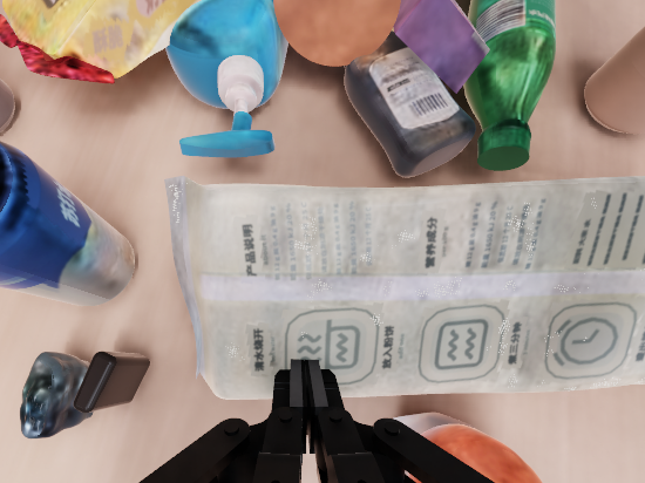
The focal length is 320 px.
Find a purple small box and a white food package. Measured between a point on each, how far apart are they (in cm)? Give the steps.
Purple small box: at (442, 36), depth ≈ 22.1 cm
White food package: at (472, 303), depth ≈ 14.4 cm
Difference in the image plane ≈ 18.1 cm
Depth difference = 22.1 - 14.4 = 7.7 cm
Straight-line distance = √(difference in the image plane² + depth difference²) = √(18.1² + 7.7²) = 19.7 cm
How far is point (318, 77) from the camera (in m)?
0.286
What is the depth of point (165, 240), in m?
0.247
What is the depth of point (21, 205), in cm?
13.6
